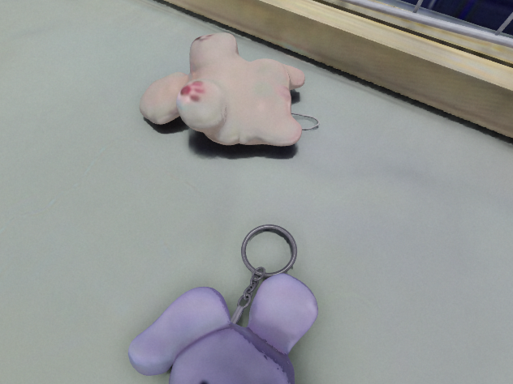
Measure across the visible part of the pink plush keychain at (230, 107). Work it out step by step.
Actual span ≈ 5.5 cm
Endpoints: (219, 143), (245, 60)
Span in pixels = √((245 − 219)² + (143 − 60)²) = 87 px
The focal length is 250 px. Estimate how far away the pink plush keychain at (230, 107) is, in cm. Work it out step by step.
Depth = focal length × actual span / span in pixels = 250 × 5.5 / 87 = 15.8 cm
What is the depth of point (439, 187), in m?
0.157
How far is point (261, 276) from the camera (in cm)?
12.4
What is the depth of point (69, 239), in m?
0.140
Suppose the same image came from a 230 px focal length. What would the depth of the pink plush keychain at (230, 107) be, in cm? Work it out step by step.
Depth = focal length × actual span / span in pixels = 230 × 5.5 / 87 = 14.5 cm
